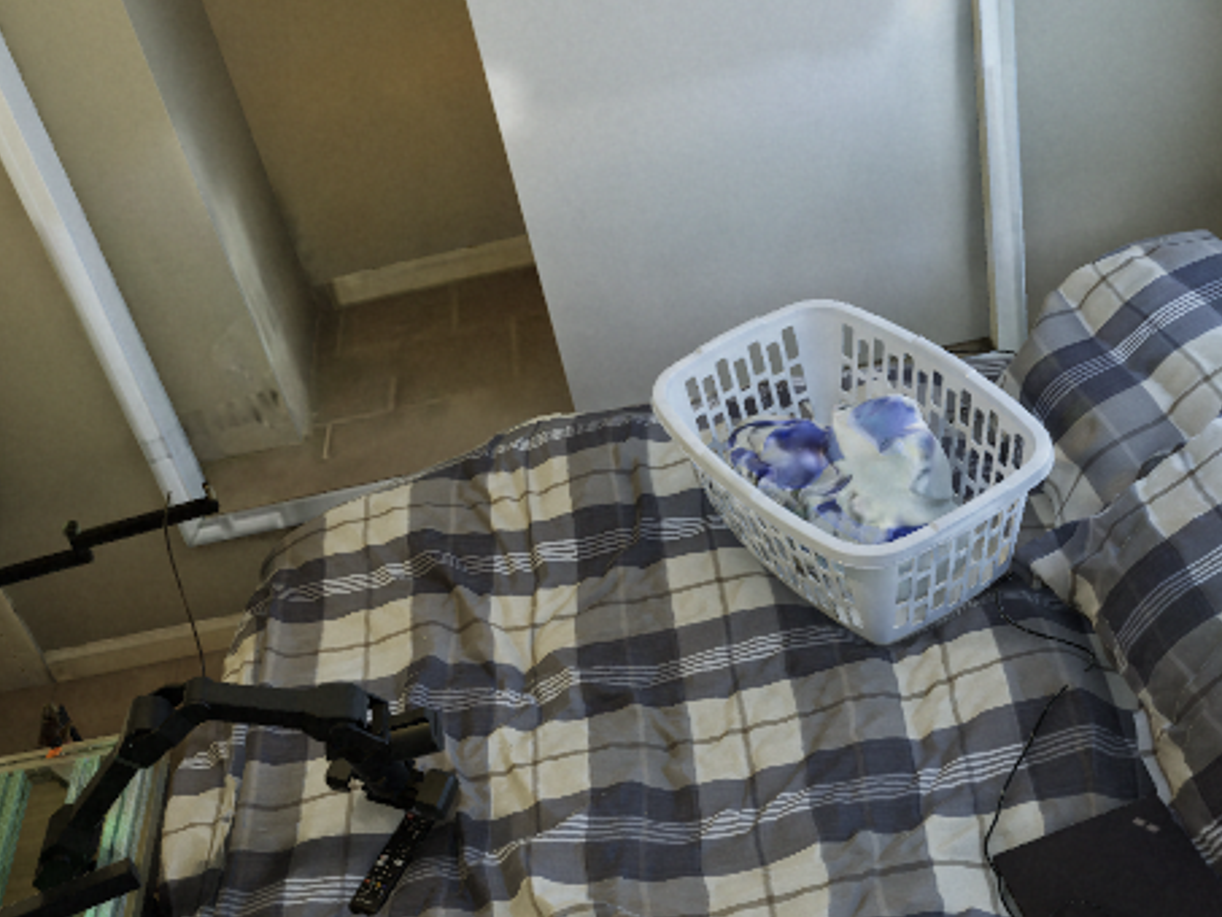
* **the white laundry basket near (818,327) real width:** 0.59 metres
* **camera-nearest of the white laundry basket near (818,327) and the black remote:** the black remote
* **d(the white laundry basket near (818,327), the black remote near (408,832)):** 1.06 metres
